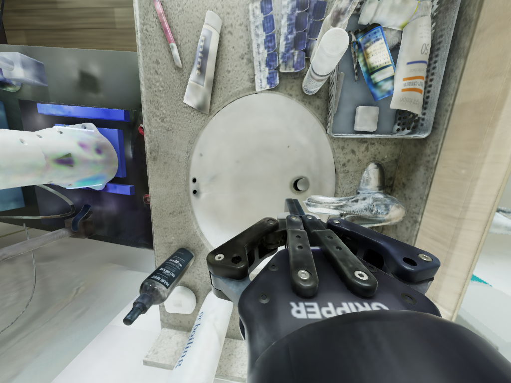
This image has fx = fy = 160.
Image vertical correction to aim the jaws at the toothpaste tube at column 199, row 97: up
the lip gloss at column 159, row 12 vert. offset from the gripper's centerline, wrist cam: 28 centimeters up
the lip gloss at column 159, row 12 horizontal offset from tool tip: 23 centimeters left
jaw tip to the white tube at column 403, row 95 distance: 27 centimeters
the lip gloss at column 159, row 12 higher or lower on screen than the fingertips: higher
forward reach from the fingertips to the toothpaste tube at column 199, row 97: 22 centimeters
